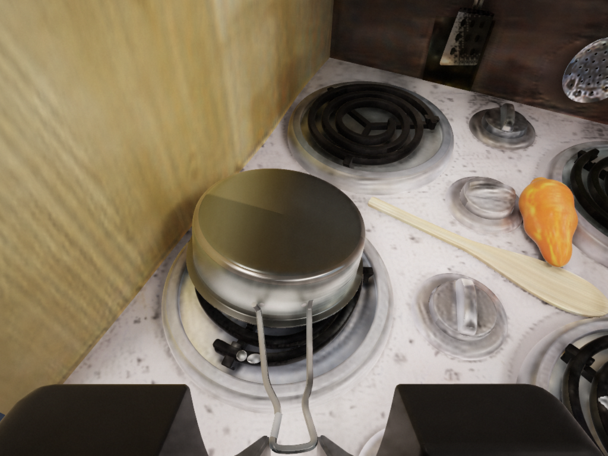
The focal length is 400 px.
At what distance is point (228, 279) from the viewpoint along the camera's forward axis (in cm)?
17.9

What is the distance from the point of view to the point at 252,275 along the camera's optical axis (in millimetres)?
173

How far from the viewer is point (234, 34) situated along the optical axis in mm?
239

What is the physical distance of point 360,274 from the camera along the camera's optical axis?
21.9 cm

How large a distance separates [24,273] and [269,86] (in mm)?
208

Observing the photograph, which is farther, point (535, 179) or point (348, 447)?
point (535, 179)

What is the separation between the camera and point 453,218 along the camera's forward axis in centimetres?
28.0

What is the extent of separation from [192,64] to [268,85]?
96mm

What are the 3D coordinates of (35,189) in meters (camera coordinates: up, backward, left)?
(0.015, -0.154, 0.103)

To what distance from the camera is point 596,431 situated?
18.2cm

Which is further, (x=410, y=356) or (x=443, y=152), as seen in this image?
(x=443, y=152)

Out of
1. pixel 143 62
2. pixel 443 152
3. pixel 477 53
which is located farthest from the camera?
pixel 477 53

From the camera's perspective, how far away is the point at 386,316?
21.8 cm

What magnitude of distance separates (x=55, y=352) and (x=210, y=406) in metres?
0.08

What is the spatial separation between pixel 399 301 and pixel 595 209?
0.485 feet

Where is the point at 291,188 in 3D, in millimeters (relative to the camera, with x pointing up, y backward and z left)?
(22, -222, 7)

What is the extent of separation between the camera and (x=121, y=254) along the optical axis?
214mm

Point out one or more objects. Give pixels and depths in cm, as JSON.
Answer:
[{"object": "silver slotted ladle", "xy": [596, 47], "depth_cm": 30.2}, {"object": "slotted spatula", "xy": [475, 15], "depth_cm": 32.3}, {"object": "stove knob", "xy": [462, 313], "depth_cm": 21.5}, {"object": "orange vegetable", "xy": [540, 201], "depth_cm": 25.4}, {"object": "silver metal pot", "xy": [287, 247], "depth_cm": 18.7}]
